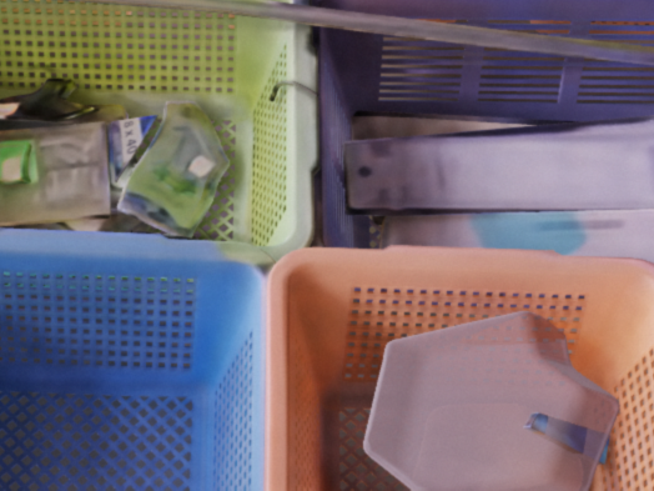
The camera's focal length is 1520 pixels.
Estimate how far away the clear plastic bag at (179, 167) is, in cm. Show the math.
Real size ≈ 6.7 cm
Edge pixels: (146, 150), (217, 187)
Size in the image = √((217 - 146)² + (187 - 150)²) = 80 px
Depth = focal length · real size / size in the image = 1520 · 6.7 / 80 = 127.3 cm
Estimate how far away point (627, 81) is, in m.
1.268
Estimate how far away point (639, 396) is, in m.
1.049
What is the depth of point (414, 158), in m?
1.221
